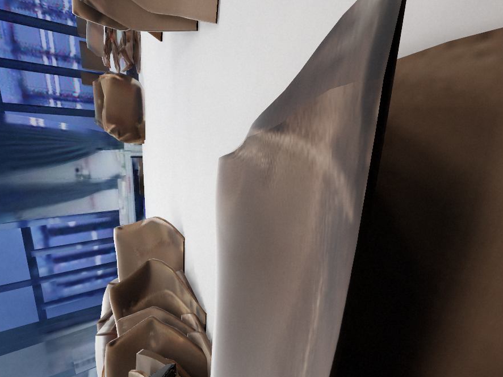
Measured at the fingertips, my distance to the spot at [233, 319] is 3.8 inches.
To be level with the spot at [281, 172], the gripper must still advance 2.0 inches.
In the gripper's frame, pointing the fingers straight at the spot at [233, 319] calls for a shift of 0.6 inches left and 1.7 inches down.
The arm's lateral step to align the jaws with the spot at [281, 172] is 0.9 inches right.
